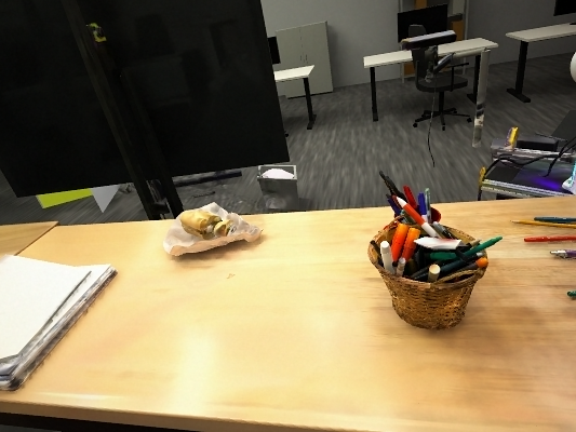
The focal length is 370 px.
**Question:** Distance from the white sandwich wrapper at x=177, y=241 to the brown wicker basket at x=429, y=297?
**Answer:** 26.0in

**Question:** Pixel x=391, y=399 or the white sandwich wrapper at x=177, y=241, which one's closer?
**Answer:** Pixel x=391, y=399

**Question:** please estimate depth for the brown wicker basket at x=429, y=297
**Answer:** 21.5in

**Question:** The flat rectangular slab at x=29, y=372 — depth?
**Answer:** 25.8in

